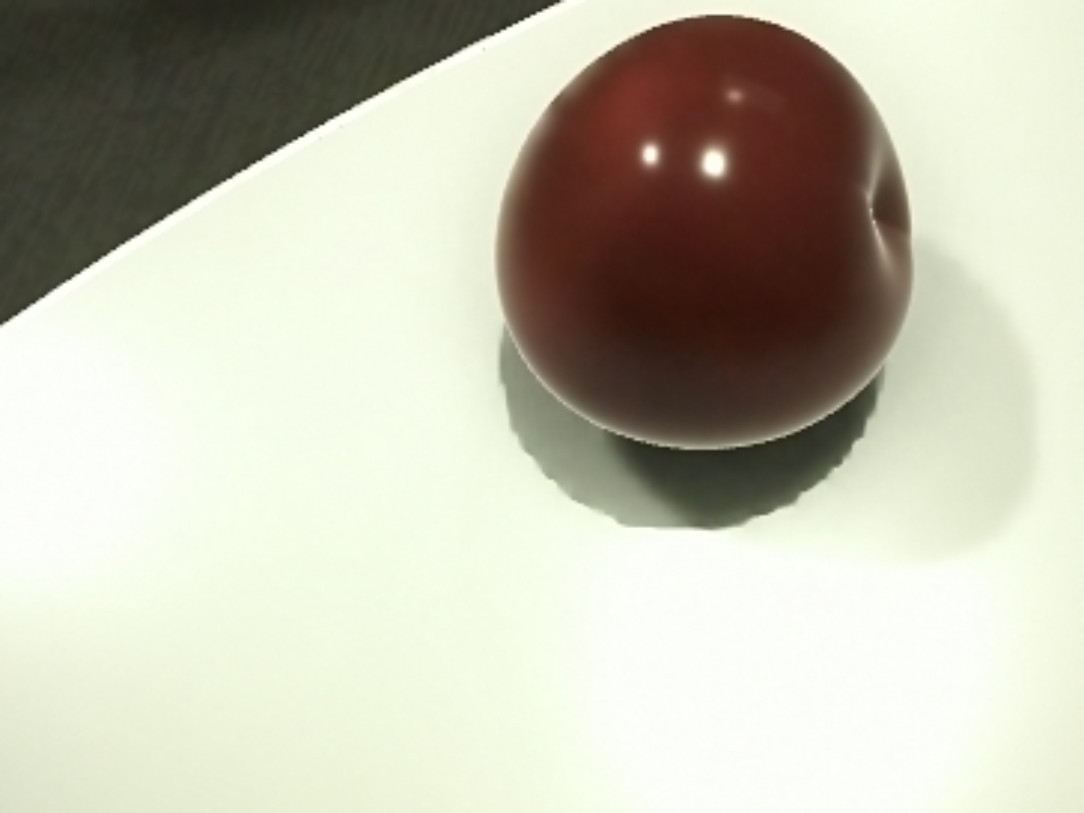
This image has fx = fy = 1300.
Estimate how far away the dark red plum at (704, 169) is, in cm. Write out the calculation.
True size ≈ 5.1 cm
Opposite edges: (704, 14), (704, 448)
Size in the image = 448 - 14 = 434 px
Depth = focal length × true size / size in the image = 1300 × 5.1 / 434 = 15.3 cm
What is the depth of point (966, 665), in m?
0.170
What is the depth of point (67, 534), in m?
0.181
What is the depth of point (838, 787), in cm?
16.5
